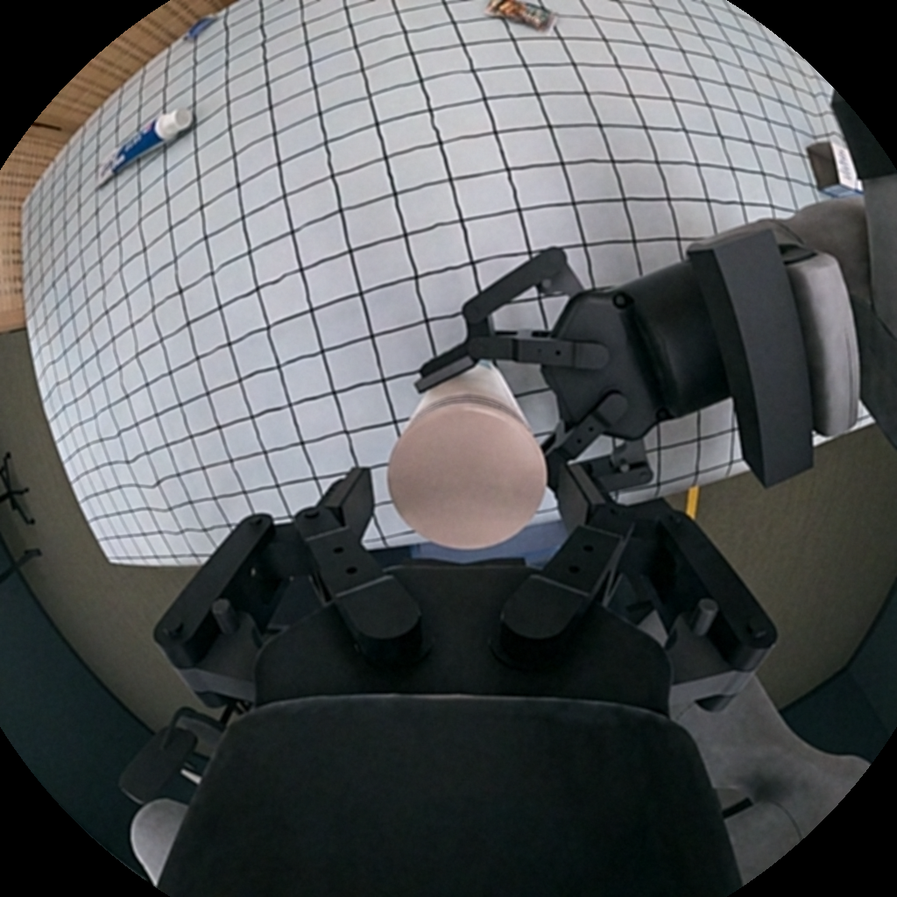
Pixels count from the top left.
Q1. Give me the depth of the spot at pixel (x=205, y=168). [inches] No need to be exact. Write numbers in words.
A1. Nine inches.

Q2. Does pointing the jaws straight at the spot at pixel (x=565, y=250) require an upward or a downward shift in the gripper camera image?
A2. Up.

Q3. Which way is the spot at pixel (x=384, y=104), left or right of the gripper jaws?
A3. Left.

